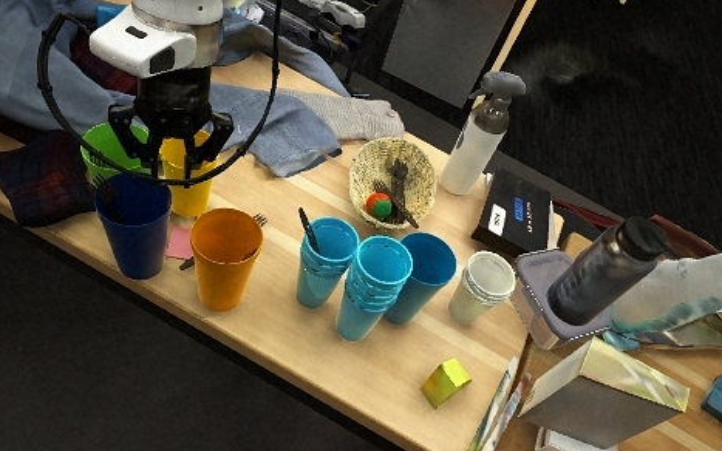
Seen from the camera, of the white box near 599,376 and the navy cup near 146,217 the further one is the navy cup.
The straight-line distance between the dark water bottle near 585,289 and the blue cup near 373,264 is 32.3 cm.
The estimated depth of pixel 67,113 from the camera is 85.8 cm.
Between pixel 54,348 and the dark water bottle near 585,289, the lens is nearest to the dark water bottle near 585,289.
